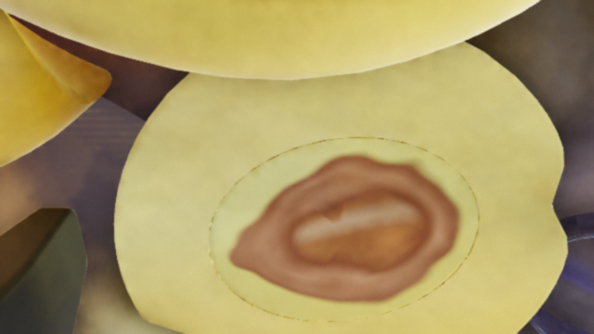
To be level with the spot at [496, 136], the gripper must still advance 0.8 cm.
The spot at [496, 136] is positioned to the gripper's right.
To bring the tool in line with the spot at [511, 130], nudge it right.
